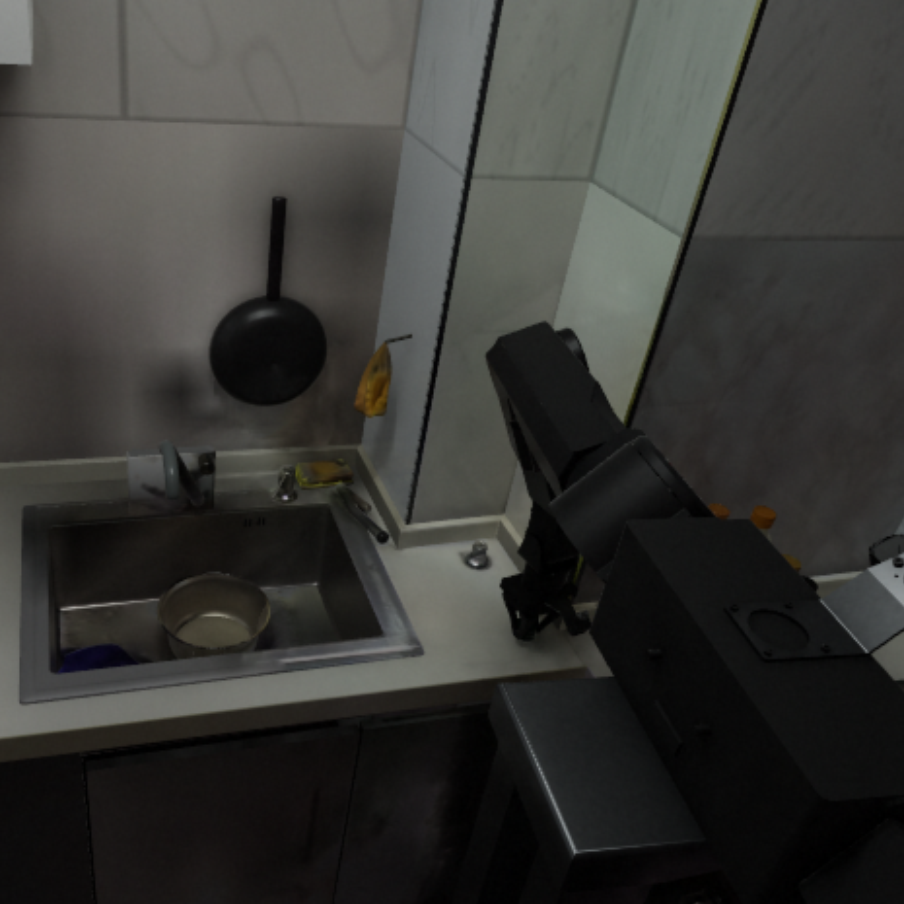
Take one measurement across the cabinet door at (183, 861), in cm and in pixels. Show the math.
Physical size ≈ 40.0 cm
Opposite edges: (95, 874), (341, 840)
Size in pixels = sqrt((341 - 95)^2 + (874 - 840)^2) = 248 px
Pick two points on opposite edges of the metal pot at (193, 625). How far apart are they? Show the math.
Physical size ≈ 19.6 cm
Opposite edges: (157, 619), (270, 607)
Size in pixels = sqrt((270 - 157)^2 + (619 - 607)^2) = 114 px
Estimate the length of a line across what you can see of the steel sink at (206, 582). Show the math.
Physical size ≈ 58.7 cm
Opposite edges: (21, 605), (380, 561)
Size in pixels = sqrt((380 - 21)^2 + (605 - 561)^2) = 362 px
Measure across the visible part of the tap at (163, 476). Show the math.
Physical size ≈ 15.1 cm
Opposite edges: (128, 478), (215, 474)
Size in pixels = sqrt((215 - 128)^2 + (478 - 474)^2) = 87 px
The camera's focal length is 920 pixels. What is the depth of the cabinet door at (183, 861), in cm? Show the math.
Depth = focal length * physical size / size in pixels = 920 * 40.0 / 248 = 148.4 cm
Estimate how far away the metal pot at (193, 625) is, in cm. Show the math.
Depth = focal length * physical size / size in pixels = 920 * 19.6 / 114 = 158.2 cm
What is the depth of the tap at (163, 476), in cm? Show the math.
Depth = focal length * physical size / size in pixels = 920 * 15.1 / 87 = 159.7 cm
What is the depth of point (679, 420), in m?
1.306
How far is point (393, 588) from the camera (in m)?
1.523
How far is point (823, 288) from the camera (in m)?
1.236
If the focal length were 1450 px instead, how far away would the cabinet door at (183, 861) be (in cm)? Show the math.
Depth = focal length * physical size / size in pixels = 1450 * 40.0 / 248 = 233.9 cm
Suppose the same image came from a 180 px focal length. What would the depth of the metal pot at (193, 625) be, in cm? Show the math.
Depth = focal length * physical size / size in pixels = 180 * 19.6 / 114 = 30.9 cm
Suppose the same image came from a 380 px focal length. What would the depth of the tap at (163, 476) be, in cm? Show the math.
Depth = focal length * physical size / size in pixels = 380 * 15.1 / 87 = 66.0 cm
